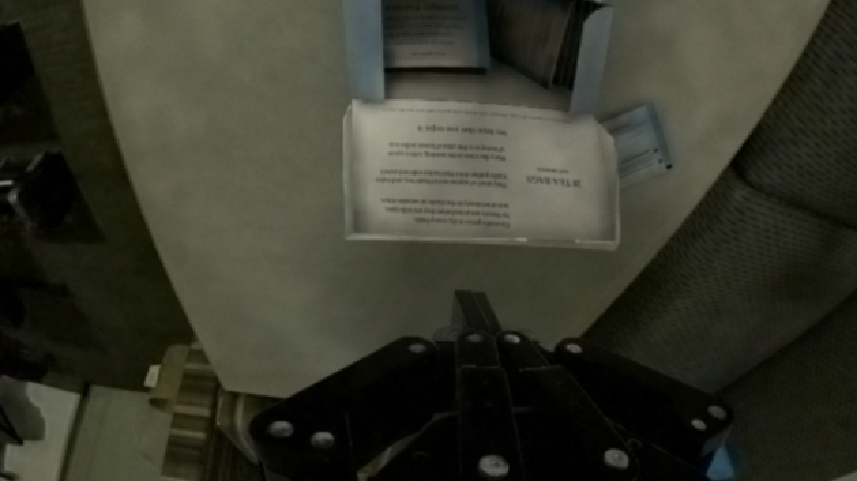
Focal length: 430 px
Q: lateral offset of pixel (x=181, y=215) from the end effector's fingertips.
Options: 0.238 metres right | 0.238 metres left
0.238 metres left
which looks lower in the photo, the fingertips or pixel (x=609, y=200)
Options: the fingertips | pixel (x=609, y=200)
the fingertips
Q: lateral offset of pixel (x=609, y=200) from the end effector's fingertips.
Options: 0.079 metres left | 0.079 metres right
0.079 metres right
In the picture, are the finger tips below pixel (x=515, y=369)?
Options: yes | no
no
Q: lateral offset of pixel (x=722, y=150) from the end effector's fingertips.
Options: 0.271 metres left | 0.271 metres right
0.271 metres right
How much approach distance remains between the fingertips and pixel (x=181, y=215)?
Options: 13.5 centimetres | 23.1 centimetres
23.1 centimetres
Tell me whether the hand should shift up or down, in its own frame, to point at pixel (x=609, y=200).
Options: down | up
up
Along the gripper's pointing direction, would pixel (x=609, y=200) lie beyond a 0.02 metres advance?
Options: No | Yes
Yes
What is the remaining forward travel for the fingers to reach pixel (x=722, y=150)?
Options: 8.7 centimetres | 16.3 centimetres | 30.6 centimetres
16.3 centimetres
